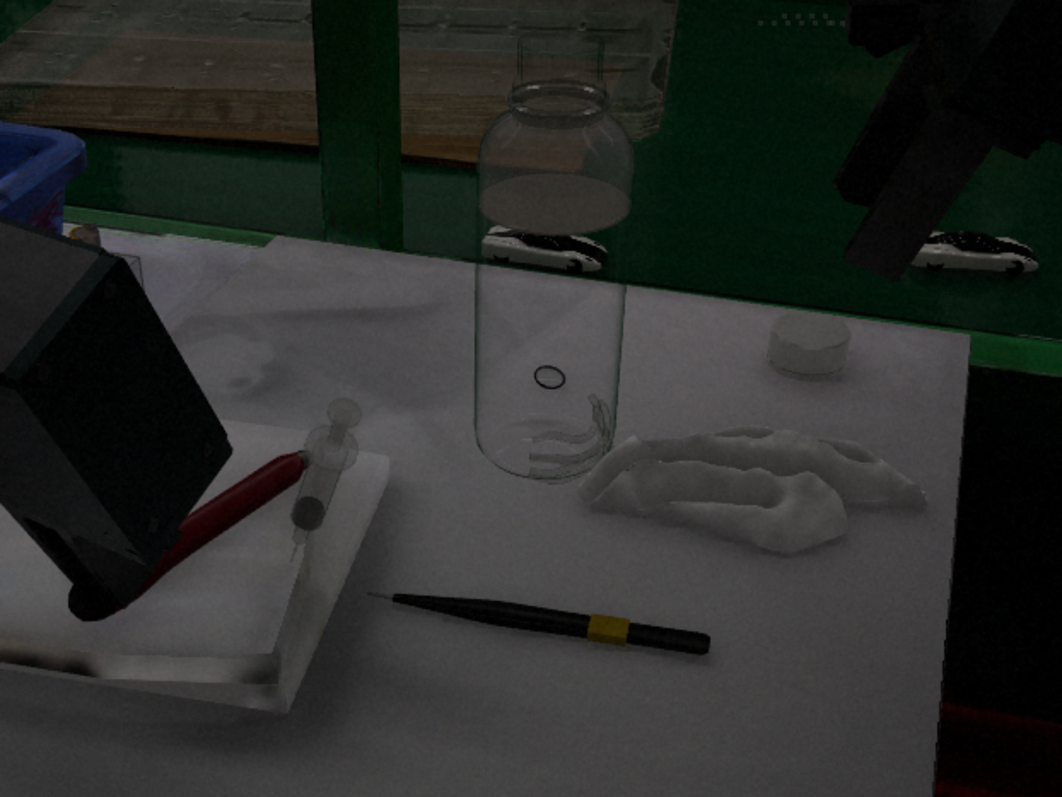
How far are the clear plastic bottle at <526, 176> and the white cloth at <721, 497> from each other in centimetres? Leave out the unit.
15.8
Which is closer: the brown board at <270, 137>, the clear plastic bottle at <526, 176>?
clear plastic bottle
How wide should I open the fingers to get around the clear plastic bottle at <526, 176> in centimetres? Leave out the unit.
6.1
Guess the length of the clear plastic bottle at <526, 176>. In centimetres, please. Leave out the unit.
18.7
